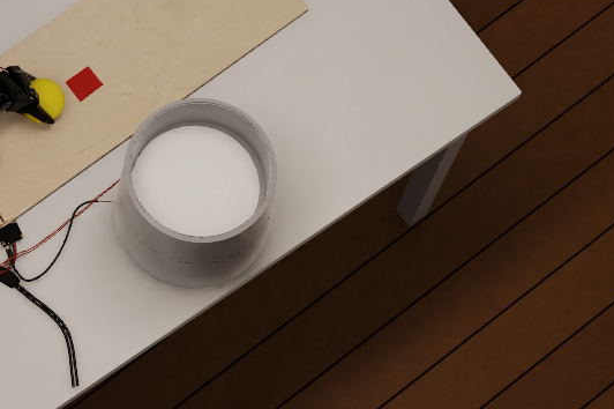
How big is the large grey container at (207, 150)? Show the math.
Physical span ≈ 24.1 cm
Opposite edges: (120, 178), (272, 208)
Apparent span = √((272 - 120)² + (208 - 178)²) = 155 px
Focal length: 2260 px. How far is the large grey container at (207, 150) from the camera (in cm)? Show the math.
Depth = focal length · physical span / apparent span = 2260 · 24.1 / 155 = 351.4 cm
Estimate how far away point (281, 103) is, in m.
3.81
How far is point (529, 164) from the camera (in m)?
4.56
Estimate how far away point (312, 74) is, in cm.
383.2
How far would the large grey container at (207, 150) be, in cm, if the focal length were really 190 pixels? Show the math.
Depth = focal length · physical span / apparent span = 190 · 24.1 / 155 = 29.5 cm
